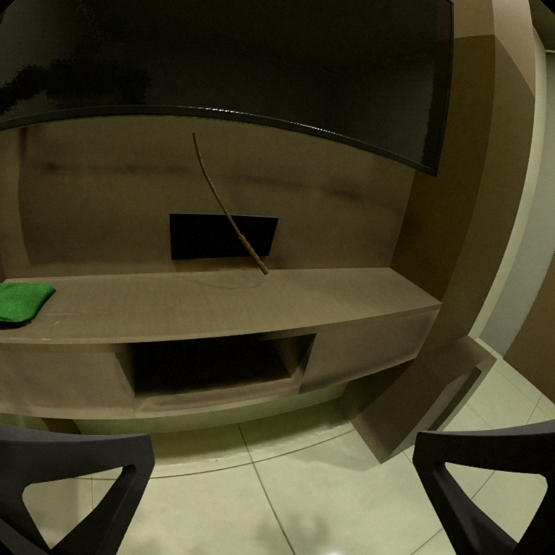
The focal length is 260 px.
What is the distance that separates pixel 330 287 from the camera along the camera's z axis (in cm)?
60.4

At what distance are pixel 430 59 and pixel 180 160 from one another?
2.042 feet

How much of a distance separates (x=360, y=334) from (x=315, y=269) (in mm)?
228

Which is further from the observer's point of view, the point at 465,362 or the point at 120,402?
the point at 465,362

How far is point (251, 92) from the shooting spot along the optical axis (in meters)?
0.337

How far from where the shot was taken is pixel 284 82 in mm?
345

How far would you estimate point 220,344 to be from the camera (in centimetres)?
39.4

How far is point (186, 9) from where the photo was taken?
0.230 m

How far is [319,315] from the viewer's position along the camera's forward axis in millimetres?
485

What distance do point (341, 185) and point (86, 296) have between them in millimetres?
613

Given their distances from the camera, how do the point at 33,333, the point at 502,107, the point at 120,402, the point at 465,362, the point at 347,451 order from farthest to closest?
the point at 347,451 → the point at 465,362 → the point at 502,107 → the point at 120,402 → the point at 33,333

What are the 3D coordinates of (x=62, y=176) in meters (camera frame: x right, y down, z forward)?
(-0.416, -0.195, 0.363)

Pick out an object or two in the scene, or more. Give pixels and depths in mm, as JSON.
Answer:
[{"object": "green cloth", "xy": [28, 298], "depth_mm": 320}]

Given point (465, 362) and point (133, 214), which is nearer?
point (133, 214)

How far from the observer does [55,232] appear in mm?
401

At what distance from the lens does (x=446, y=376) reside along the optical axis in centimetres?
63.8

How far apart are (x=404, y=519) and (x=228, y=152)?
124.3 centimetres

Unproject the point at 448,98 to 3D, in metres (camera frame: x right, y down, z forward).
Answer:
(0.430, -0.450, 0.455)
